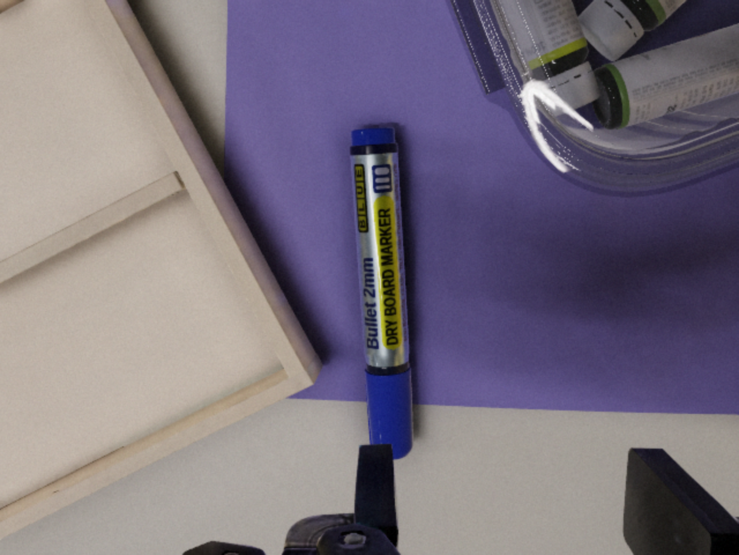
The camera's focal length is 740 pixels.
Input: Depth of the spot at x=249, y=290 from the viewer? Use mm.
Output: ~268 millimeters.
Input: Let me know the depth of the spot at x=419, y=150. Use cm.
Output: ~28.9 centimeters.
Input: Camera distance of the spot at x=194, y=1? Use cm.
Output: ~27.9 centimeters.
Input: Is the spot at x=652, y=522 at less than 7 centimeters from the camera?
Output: No.
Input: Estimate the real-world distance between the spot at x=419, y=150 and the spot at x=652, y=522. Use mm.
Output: ~178 millimeters.
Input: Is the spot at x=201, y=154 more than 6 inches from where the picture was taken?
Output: Yes.
